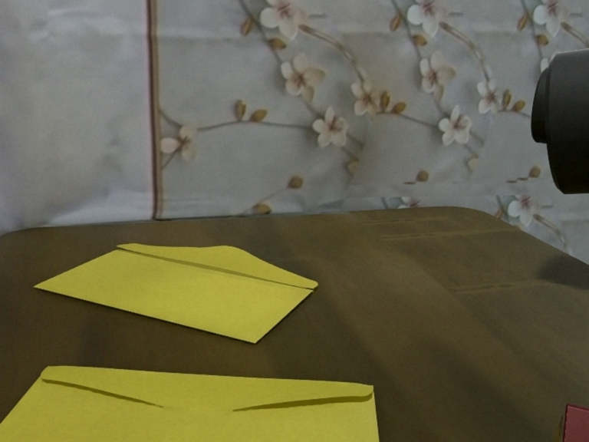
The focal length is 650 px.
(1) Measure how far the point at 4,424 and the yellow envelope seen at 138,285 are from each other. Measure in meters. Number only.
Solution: 0.208
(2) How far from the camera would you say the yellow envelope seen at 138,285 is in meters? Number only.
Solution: 0.571
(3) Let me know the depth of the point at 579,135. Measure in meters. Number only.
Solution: 0.245
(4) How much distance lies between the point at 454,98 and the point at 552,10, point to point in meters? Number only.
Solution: 0.180
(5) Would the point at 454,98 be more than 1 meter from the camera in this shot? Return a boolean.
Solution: False
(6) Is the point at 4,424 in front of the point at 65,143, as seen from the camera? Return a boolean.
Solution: True
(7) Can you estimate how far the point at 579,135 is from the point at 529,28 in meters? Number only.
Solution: 0.690
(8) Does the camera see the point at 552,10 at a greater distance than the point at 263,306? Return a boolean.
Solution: True
